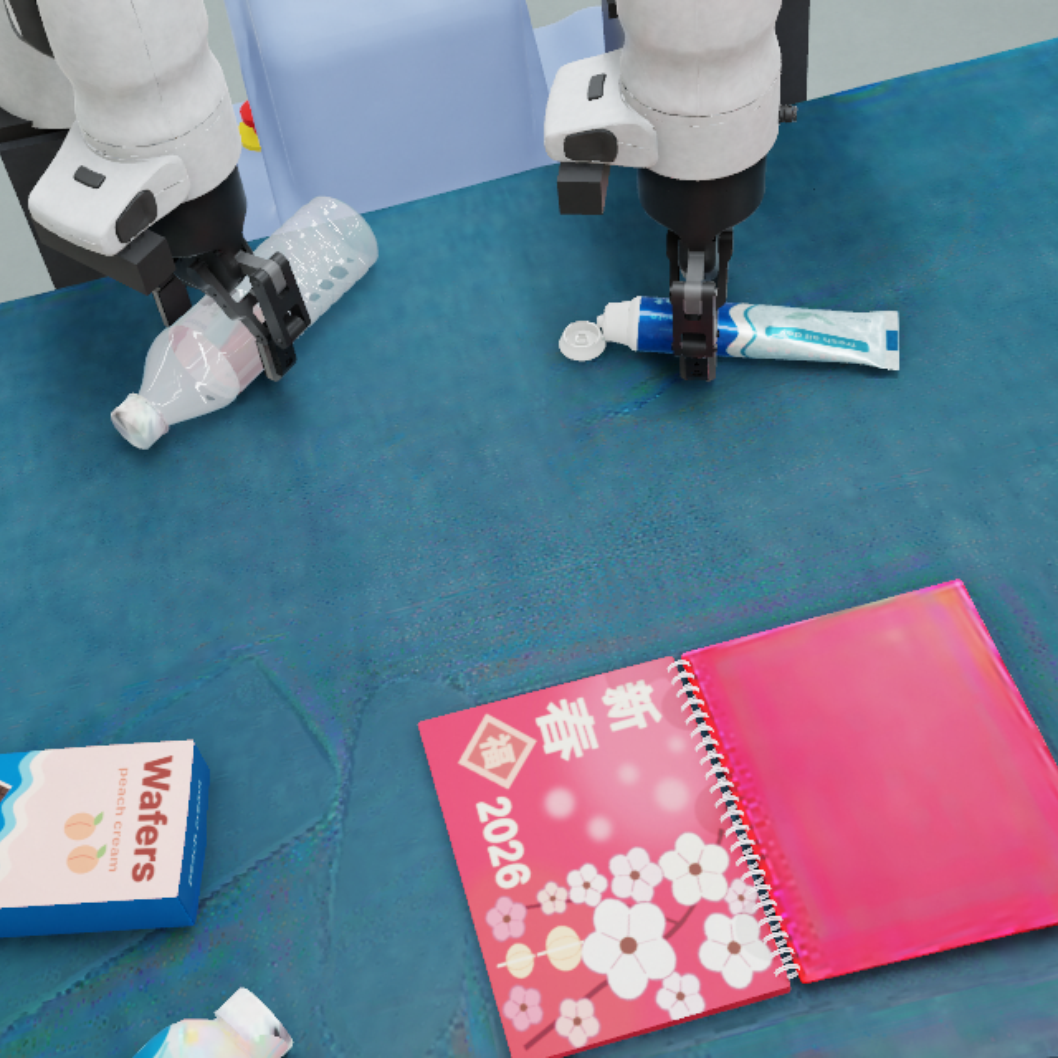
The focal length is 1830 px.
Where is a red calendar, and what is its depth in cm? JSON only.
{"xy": [609, 931], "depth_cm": 94.2}
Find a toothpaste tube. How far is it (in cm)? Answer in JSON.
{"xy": [835, 333], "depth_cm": 115.3}
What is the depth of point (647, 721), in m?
1.014
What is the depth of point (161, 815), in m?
0.988
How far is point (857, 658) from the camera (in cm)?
101.1
